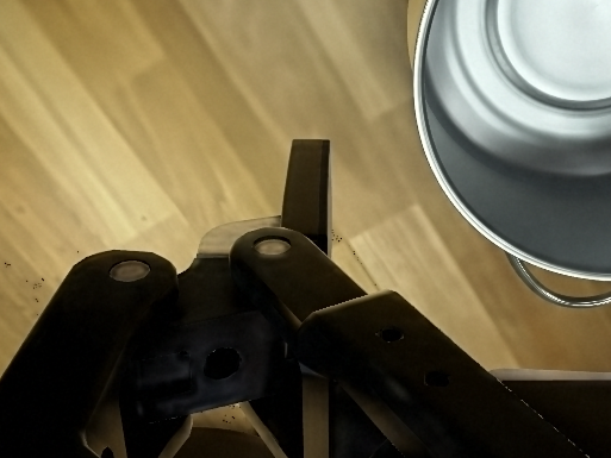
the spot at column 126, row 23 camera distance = 10 inches.
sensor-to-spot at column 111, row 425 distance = 4 inches.
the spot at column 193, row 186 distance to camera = 11 inches.
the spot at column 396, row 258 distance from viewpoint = 12 inches.
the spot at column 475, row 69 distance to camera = 11 inches.
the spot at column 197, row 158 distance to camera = 11 inches.
